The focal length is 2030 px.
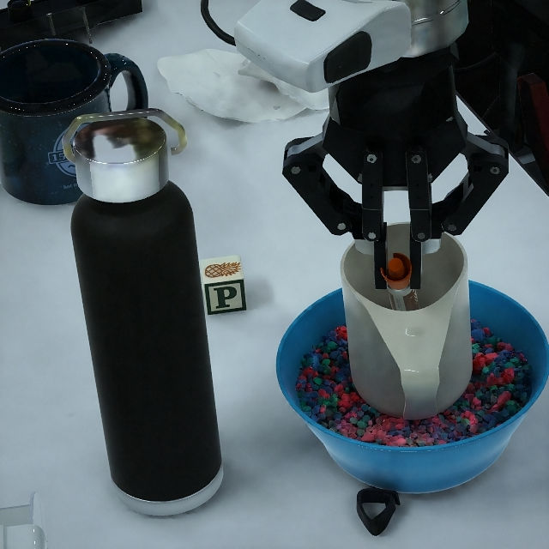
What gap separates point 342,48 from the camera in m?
1.062

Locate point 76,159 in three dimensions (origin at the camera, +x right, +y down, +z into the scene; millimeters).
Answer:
(-113, -66, 1157)

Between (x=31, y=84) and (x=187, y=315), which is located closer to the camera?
(x=187, y=315)

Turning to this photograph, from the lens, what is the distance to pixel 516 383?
1304 millimetres

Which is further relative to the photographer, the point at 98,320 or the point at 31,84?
the point at 31,84

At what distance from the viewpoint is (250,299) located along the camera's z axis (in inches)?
57.92

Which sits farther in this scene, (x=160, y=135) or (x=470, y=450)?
(x=470, y=450)

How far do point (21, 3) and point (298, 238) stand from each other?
1.308ft

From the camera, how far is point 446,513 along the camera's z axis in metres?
1.284

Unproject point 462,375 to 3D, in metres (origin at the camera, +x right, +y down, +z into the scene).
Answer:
(0.120, 0.064, 1.291)

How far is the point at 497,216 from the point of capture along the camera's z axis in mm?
1530

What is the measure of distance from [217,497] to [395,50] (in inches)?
14.29

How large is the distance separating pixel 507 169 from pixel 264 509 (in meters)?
0.286

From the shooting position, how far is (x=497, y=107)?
3.053m

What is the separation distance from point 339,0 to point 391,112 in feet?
0.250

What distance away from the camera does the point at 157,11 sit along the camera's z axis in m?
1.809

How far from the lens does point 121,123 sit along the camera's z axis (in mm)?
1175

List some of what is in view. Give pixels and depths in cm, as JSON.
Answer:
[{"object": "small wooden block", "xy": [222, 298], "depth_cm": 145.0}, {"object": "blue bowl", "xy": [430, 473], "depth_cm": 126.7}, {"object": "black water bottle", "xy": [154, 288], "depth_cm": 118.5}]
